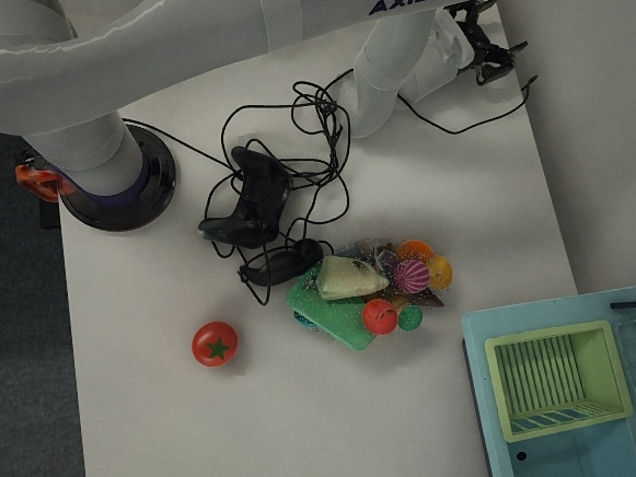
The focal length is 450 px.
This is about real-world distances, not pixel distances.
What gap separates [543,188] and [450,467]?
469 millimetres

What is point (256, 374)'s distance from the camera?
2.078 ft

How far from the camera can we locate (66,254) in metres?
0.625

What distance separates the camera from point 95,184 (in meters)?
0.543

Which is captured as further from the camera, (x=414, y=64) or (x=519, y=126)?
(x=519, y=126)

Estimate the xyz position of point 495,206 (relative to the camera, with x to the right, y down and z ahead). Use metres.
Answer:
(0.291, -0.053, 0.741)

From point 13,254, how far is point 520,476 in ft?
4.480

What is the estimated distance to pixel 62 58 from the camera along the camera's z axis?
0.321m

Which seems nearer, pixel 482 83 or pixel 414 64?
pixel 414 64

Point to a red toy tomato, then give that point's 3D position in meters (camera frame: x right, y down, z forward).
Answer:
(223, 340), at (-0.123, 0.134, 0.591)

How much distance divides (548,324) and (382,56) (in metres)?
0.412

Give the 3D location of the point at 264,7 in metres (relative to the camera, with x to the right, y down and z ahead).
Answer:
(-0.041, -0.177, 0.346)

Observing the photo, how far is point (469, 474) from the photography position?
2.140ft

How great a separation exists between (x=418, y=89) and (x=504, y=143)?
188 millimetres

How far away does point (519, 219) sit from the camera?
74.3cm

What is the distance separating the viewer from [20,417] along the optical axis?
48.04 inches

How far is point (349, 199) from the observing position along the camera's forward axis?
70.4 cm

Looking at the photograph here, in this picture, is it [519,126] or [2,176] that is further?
[2,176]

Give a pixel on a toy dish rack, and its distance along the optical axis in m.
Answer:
(584, 342), 0.644 m
